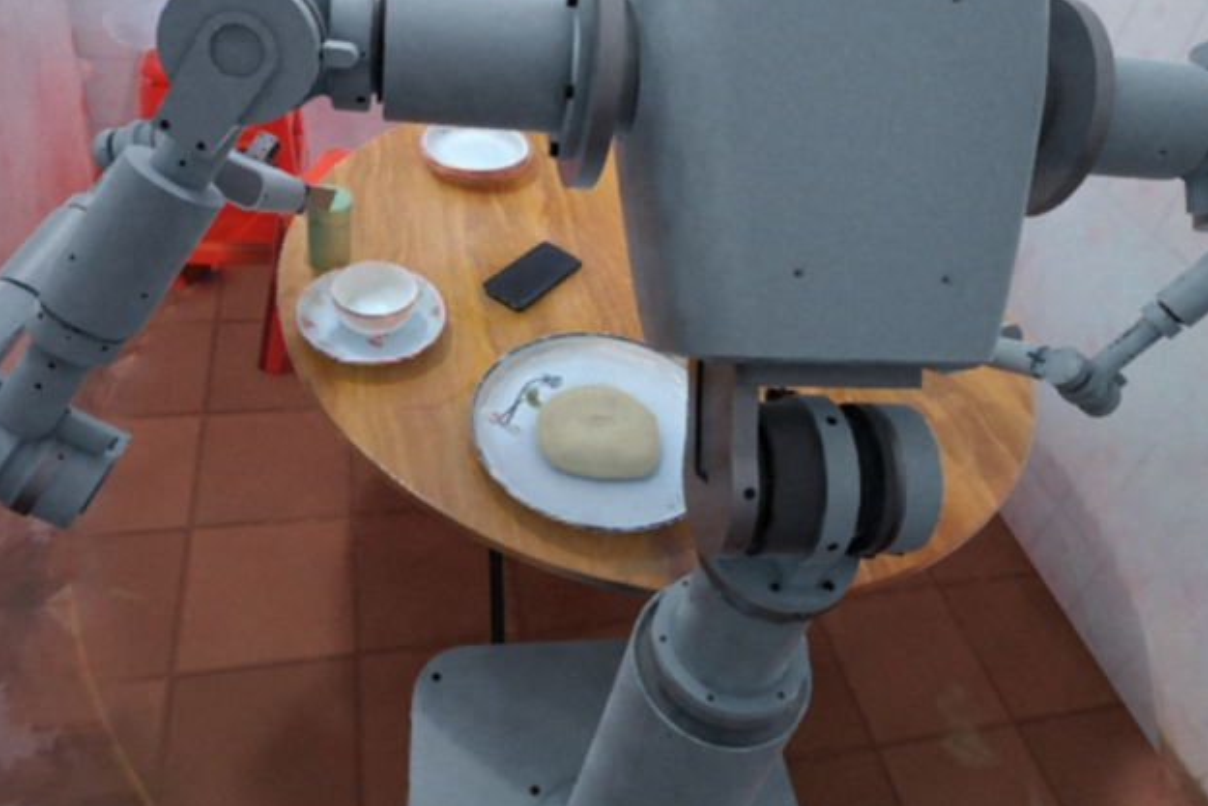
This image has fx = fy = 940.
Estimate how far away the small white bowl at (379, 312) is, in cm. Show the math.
Real span ≈ 12.0 cm
Edges: (330, 298), (417, 298)
Span in pixels = 417 − 330 = 87 px
Distance = focal length × real span / span in pixels = 940 × 12.0 / 87 = 129.7 cm
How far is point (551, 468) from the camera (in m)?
1.157
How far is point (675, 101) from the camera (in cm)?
57.9
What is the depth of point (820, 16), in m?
0.579
